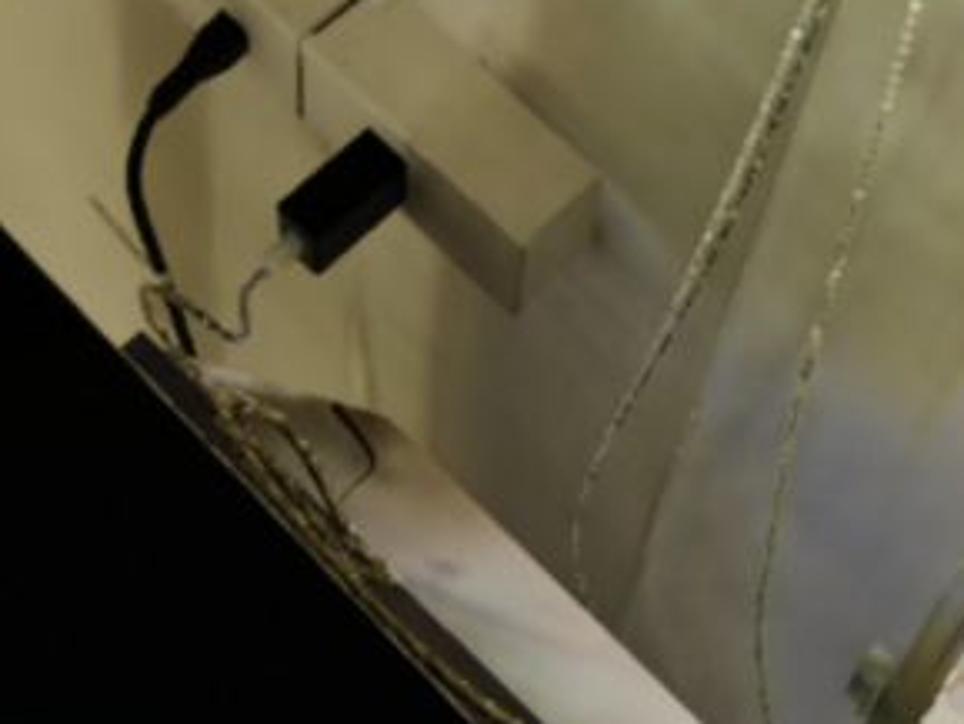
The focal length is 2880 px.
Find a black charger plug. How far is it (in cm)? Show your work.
Pixel: (368, 198)
Endpoints: (263, 269), (397, 153)
Size in pixels = √((397 − 263)² + (269 − 153)²) = 177 px
Actual size ≈ 6.7 cm
Distance from the camera = focal length × actual size ÷ size in pixels = 2880 × 6.7 ÷ 177 = 109.0 cm
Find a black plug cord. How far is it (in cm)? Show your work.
Pixel: (221, 35)
Endpoints: (157, 107), (239, 25)
Size in pixels = √((239 − 157)² + (107 − 25)²) = 116 px
Actual size ≈ 4.6 cm
Distance from the camera = focal length × actual size ÷ size in pixels = 2880 × 4.6 ÷ 116 = 114.2 cm
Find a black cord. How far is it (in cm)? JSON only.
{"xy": [158, 275], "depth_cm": 121.6}
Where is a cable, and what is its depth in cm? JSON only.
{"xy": [278, 498], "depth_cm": 69.7}
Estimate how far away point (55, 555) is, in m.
0.633
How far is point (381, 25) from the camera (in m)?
1.121
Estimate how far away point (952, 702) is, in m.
1.241
